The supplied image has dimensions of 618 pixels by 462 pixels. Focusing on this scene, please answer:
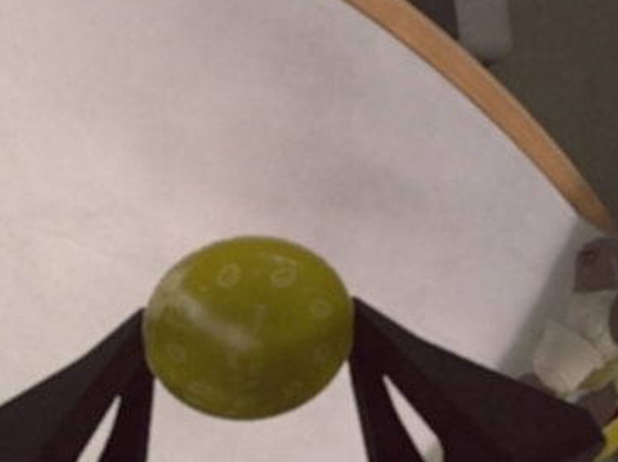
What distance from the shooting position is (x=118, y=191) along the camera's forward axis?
7.21 inches

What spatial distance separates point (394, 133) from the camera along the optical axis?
200 millimetres

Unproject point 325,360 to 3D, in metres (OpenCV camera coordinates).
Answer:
(0.005, 0.036, 0.107)

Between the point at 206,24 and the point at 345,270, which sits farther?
the point at 345,270

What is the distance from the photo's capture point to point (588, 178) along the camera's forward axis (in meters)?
0.97

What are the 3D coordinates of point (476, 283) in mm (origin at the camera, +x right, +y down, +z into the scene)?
(107, 34, 242)

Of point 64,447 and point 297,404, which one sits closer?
point 64,447

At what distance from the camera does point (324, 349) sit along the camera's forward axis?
4.15 inches

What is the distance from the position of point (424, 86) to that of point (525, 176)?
3.50 inches

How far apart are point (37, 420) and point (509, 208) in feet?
0.82

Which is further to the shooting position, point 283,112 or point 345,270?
point 345,270

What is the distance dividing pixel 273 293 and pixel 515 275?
210mm

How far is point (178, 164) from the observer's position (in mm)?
185

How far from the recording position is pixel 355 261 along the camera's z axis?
0.22 m

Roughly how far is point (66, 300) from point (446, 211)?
221mm

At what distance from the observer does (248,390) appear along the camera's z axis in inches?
4.04

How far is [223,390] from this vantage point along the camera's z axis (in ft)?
0.33
